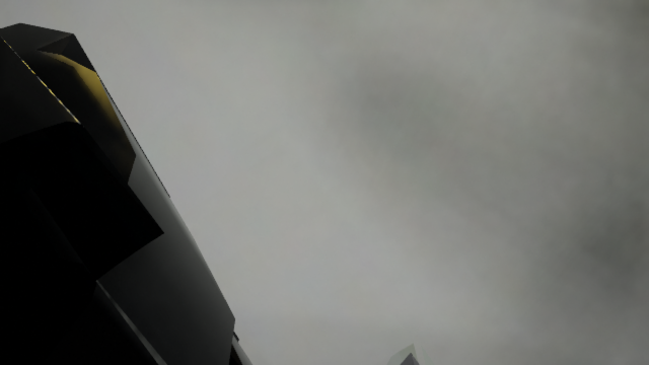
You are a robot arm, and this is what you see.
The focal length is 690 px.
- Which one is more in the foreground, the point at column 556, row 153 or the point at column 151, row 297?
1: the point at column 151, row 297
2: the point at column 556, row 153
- 1
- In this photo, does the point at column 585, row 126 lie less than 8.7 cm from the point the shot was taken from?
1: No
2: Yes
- 1
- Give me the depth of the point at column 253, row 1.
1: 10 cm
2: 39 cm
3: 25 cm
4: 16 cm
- 4
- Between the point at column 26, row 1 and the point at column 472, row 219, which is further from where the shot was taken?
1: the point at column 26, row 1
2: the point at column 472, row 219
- 1
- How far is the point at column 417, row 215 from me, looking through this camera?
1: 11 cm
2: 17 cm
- 2
